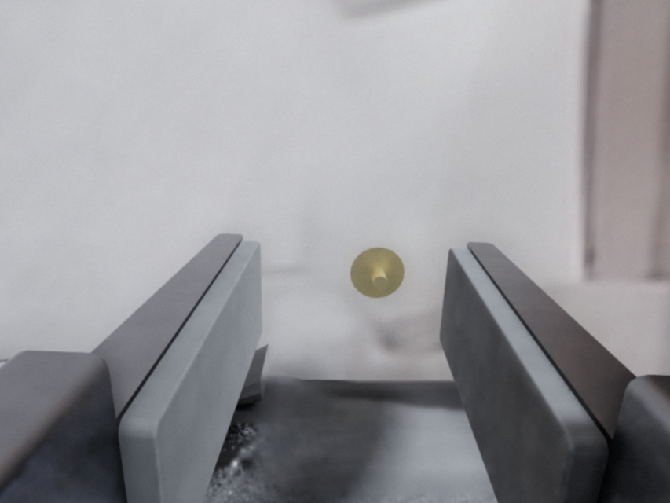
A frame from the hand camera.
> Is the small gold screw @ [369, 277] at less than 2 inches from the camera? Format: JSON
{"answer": false}
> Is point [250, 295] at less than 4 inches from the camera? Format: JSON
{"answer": true}
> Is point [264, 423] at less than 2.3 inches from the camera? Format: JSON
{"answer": false}
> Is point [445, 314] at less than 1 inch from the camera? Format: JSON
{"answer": false}
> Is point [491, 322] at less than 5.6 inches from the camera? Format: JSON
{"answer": true}
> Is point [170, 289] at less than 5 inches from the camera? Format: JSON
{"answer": true}
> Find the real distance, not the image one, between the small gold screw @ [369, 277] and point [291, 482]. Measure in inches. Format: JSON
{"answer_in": 1.7}
